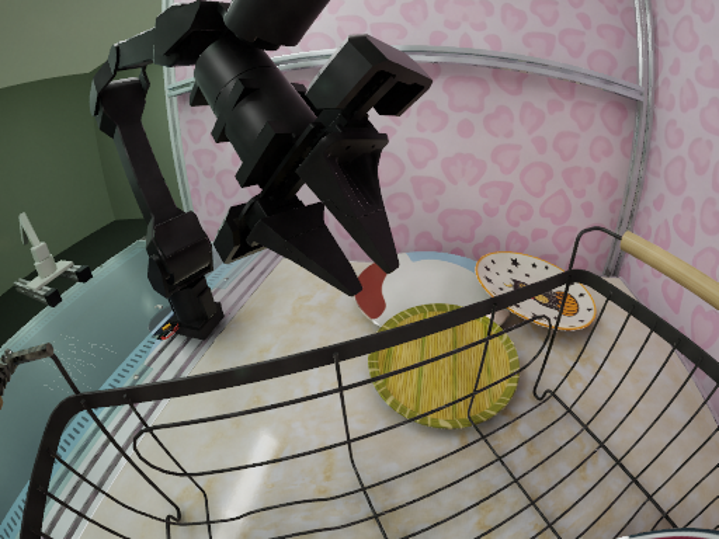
the spot at pixel 524,406 camera distance: 287 mm
real distance the spot at pixel 524,406 to the black wire dish rack at 680,344: 183 mm
nearest pick (the black wire dish rack at 680,344, the spot at pixel 556,475): the black wire dish rack at 680,344
